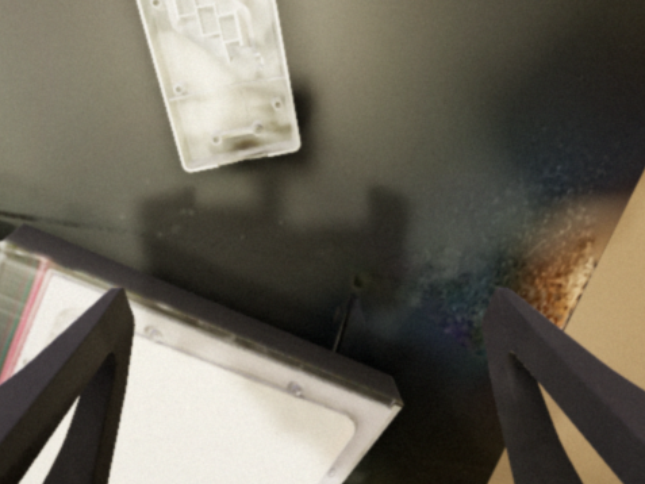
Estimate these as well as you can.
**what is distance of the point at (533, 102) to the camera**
Around 27.0 cm.

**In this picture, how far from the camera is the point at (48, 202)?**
It's about 25.5 cm away.

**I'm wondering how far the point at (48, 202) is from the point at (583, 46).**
Around 29.5 cm, point to point.

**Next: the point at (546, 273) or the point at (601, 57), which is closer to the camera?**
Closer: the point at (601, 57)

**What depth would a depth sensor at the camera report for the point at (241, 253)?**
The camera is 28.1 cm from the point at (241, 253).

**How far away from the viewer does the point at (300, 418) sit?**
Roughly 29.1 cm from the viewpoint.

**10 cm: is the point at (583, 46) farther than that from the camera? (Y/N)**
Y

